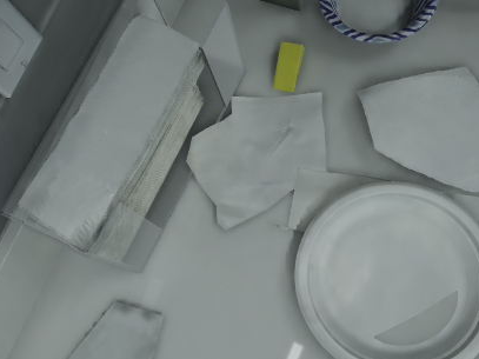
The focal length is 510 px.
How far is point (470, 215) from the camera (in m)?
0.581
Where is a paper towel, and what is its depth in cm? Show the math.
Location: (226, 154)
Opposite edges: (197, 180), (322, 116)
Size in the image = sqrt((322 - 197)^2 + (180 - 116)^2) = 140 px
Actual size: about 18.1 cm
Distance from the camera = focal length * actual size / size in the image = 510 * 18.1 / 140 = 65.9 cm
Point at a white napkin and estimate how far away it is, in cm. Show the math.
Location: (425, 133)
Opposite edges: (429, 73), (458, 188)
Size in the image = sqrt((458 - 429)^2 + (188 - 73)^2) = 119 px
Actual size: about 14.8 cm
Distance from the camera = focal length * actual size / size in the image = 510 * 14.8 / 119 = 63.4 cm
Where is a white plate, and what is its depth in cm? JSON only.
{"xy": [341, 260], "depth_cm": 60.8}
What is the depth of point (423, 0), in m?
0.652
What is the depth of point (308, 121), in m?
0.658
